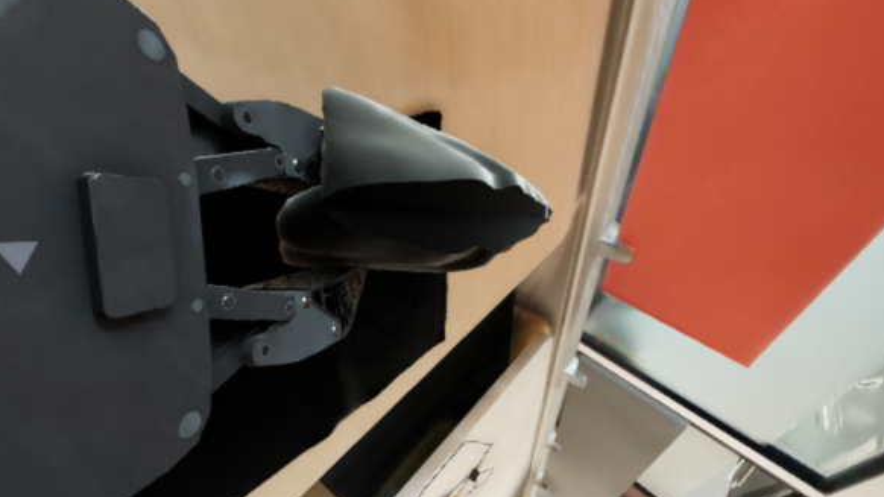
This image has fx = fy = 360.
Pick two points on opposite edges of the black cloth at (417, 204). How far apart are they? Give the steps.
Physical size: about 8.2 cm
Endpoints: (394, 270), (443, 132)
Size in the image = sqrt((443 - 394)^2 + (270 - 132)^2) = 146 px
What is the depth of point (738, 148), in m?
0.497
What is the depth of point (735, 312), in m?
0.638
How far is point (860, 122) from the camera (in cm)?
40.7
